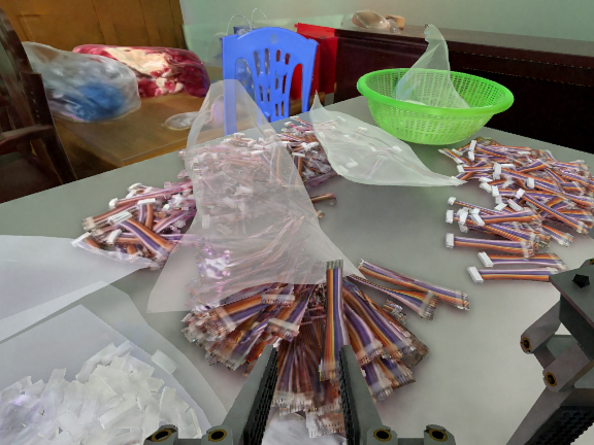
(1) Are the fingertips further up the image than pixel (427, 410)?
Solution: yes
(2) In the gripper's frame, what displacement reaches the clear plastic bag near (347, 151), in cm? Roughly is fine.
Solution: 5 cm right, 18 cm up, 27 cm forward
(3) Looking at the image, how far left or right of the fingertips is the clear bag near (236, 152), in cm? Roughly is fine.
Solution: 8 cm left
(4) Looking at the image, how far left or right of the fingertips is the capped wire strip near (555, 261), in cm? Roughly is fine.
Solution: 29 cm right
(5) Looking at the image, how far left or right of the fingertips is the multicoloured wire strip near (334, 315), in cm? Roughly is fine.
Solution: 2 cm right
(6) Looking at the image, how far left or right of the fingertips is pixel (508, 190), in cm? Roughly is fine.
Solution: 29 cm right
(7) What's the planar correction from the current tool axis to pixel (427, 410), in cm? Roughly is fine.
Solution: 9 cm right, 6 cm down
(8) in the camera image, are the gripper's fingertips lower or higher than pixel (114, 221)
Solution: lower
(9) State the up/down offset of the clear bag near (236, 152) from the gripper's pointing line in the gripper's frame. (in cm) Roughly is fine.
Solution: 16 cm up
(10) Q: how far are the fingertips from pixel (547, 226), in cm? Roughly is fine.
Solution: 40 cm
